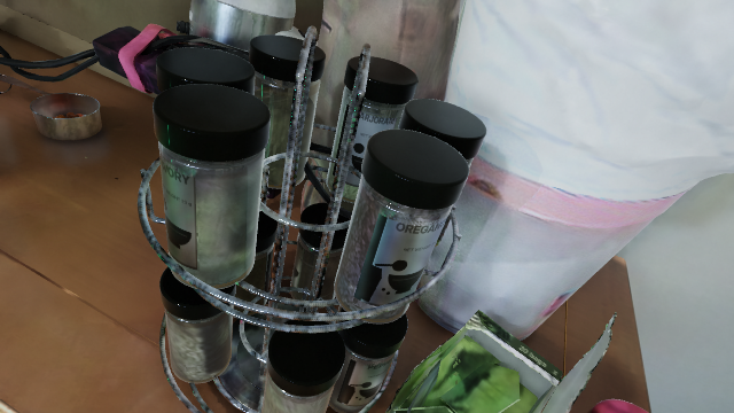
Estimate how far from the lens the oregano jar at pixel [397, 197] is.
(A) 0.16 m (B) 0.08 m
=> (A) 0.16 m
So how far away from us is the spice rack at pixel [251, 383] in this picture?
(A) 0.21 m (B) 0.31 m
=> (B) 0.31 m
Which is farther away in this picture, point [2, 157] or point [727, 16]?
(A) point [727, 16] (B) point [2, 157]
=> (B) point [2, 157]
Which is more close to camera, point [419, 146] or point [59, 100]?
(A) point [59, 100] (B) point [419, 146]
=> (B) point [419, 146]
